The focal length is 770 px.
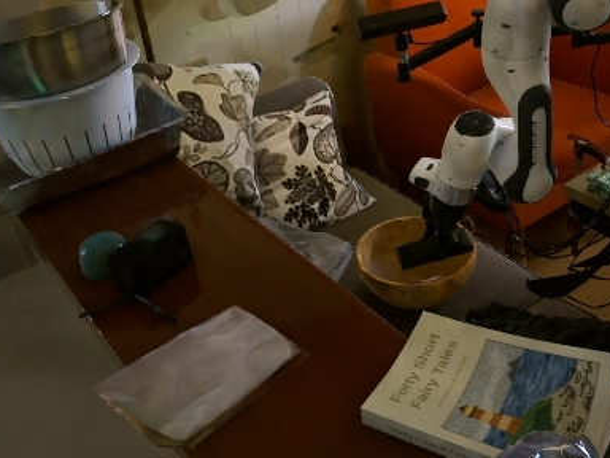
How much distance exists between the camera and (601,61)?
2478 millimetres

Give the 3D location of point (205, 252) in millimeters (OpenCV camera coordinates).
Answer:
(-125, 29, 979)

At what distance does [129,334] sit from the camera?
34.02 inches

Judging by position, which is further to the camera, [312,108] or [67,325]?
[312,108]

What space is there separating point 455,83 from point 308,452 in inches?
79.53

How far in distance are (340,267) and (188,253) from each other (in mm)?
1018

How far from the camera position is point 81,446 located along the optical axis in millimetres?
957

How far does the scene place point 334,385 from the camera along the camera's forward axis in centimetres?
75.2

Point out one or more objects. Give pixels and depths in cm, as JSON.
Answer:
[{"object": "metal bowl", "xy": [83, 54], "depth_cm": 105.1}, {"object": "metal tray", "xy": [166, 118], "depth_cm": 123.7}, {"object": "patterned pillow", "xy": [293, 167], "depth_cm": 208.4}, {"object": "white colander", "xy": [59, 135], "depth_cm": 108.9}]

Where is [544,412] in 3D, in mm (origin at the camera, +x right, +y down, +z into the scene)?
(205, 157, 654)

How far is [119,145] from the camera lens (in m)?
1.125

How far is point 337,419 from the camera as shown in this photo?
0.716m

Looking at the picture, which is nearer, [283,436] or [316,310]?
[283,436]

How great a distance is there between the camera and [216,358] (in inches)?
31.31

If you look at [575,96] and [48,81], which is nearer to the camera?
[48,81]

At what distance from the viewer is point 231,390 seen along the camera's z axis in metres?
0.758

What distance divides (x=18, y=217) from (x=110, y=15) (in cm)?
31.4

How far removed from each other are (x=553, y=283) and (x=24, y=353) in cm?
98.4
